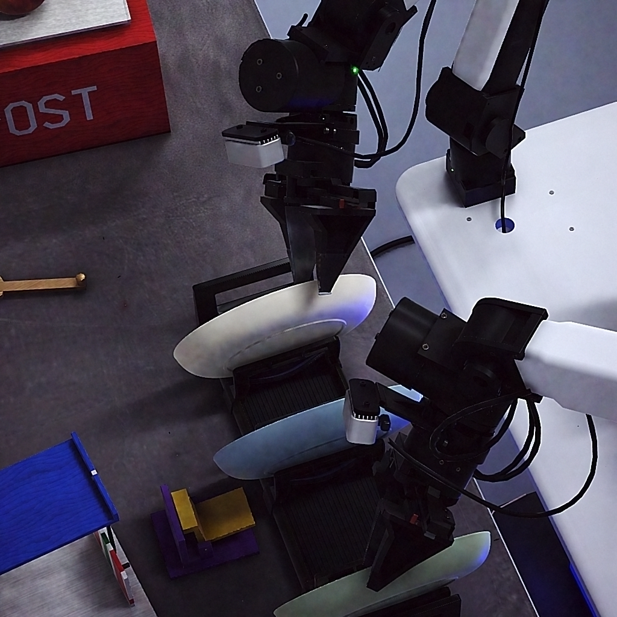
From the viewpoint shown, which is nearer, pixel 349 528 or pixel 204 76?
pixel 349 528

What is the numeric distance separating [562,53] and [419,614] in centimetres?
161.4

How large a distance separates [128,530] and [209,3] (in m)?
0.656

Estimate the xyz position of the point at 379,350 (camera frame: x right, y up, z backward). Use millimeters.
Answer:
(54, -32, -1596)

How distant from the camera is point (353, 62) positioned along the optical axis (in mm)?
1756

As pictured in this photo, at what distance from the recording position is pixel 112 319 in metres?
2.037

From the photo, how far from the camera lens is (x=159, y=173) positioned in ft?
7.019

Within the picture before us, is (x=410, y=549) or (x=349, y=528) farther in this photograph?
(x=349, y=528)

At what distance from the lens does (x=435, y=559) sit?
1.671 meters

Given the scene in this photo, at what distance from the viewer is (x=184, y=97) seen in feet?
7.206

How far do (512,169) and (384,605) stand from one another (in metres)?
0.524

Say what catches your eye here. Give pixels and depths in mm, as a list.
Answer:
- light-brown wooden hook (68, 285): 2055 mm
- purple yellow holder (215, 516): 1873 mm

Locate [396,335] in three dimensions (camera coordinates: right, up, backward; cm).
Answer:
(6.8, -2.1, -159.1)

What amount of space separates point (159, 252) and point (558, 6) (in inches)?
53.59

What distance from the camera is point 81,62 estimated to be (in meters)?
2.054

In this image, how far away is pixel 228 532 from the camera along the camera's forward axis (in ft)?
6.108

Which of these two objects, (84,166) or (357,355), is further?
(84,166)

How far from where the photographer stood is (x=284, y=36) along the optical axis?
324.8cm
